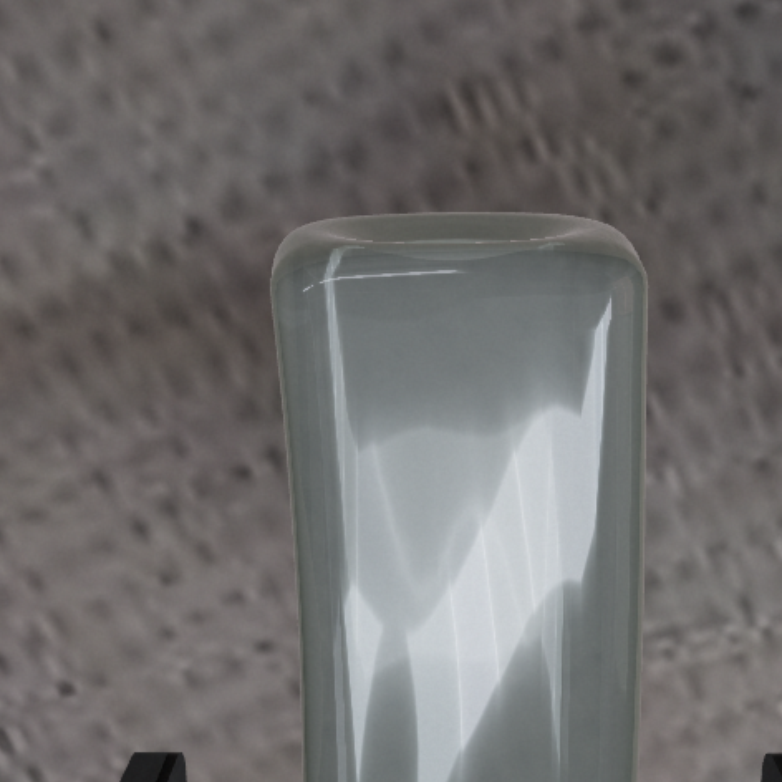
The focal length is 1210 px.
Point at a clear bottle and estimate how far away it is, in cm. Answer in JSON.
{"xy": [529, 632], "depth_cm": 18.0}
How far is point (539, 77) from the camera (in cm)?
22.1
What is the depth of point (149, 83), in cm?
22.1
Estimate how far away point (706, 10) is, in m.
0.219
